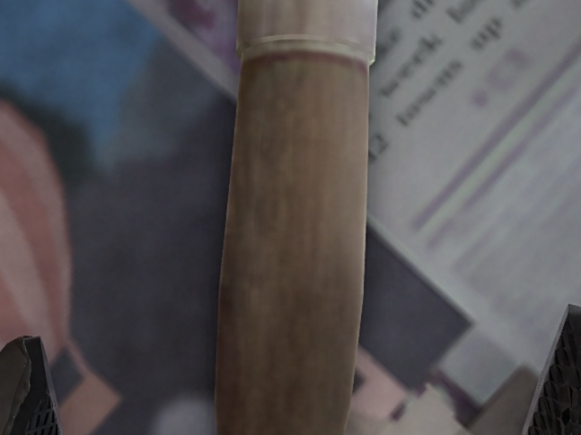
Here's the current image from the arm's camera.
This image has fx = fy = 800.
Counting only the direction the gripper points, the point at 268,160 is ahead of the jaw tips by 2 cm.
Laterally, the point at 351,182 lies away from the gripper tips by 1 cm right.
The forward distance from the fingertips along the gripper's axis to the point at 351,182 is 2 cm.
